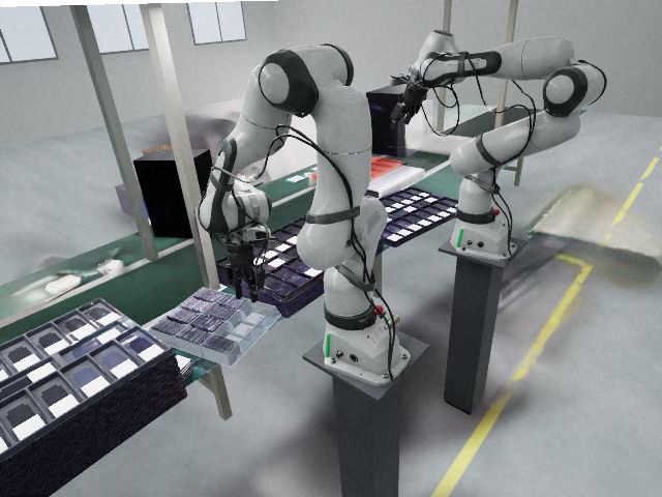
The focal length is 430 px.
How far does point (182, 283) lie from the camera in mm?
1604

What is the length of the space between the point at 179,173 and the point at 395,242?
846 mm

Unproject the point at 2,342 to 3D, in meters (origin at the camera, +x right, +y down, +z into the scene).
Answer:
(-1.040, 0.296, 1.355)

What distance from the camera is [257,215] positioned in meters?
1.067

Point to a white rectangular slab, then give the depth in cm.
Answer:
(387, 185), 219.4 cm

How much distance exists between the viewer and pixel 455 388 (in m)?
1.831

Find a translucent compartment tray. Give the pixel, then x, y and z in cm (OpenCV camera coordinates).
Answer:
(238,326), at (-28.5, 24.0, 131.6)

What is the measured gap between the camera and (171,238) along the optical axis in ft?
6.421

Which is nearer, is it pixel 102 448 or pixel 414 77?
pixel 102 448

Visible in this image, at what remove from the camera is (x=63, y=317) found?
3.780ft

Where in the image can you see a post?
[183,155]

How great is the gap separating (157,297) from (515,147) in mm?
1282

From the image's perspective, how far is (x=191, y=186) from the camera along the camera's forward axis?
1314 millimetres

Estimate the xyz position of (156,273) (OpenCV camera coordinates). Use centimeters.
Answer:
(-68.3, 9.9, 167.8)

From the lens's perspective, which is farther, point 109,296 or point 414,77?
point 109,296

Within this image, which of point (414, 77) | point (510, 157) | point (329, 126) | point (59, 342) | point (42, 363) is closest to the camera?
point (329, 126)

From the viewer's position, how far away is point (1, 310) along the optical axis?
152.0cm

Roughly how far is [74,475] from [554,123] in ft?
4.706

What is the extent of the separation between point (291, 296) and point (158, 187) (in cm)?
90.4

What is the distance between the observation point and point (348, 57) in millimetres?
853
